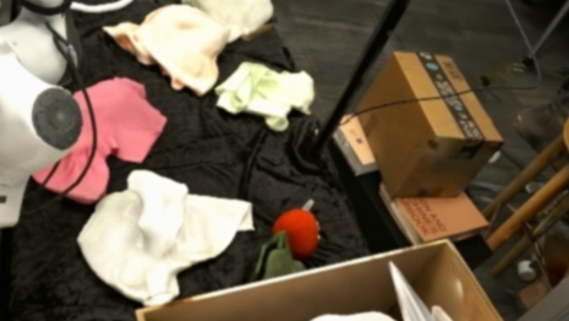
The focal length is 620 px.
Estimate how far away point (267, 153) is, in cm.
119.8
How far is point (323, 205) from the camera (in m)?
1.147
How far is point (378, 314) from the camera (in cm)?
61.9
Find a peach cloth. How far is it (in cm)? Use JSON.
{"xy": [187, 53], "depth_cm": 126.2}
